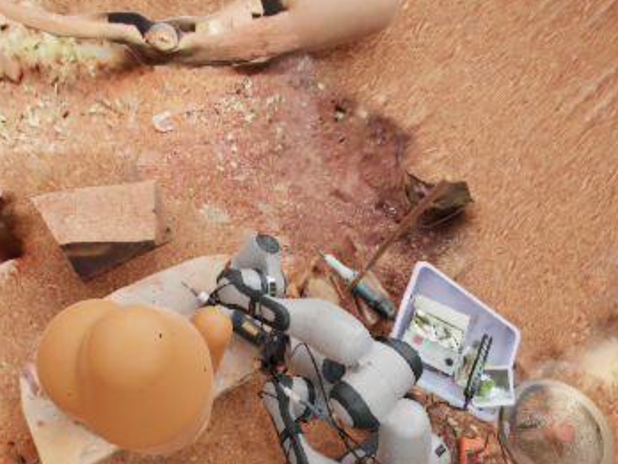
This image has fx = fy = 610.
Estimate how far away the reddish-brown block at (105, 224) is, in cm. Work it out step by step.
Real span ≈ 37.4 cm
Opposite edges: (55, 241), (163, 205)
Span in the image = √((163 − 55)² + (241 − 205)²) = 114 px
Distance = focal length × real span ÷ span in the image = 610 × 37.4 ÷ 114 = 200.1 cm
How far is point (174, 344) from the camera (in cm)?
91.5
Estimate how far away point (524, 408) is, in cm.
198.7
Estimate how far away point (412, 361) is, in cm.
126.6
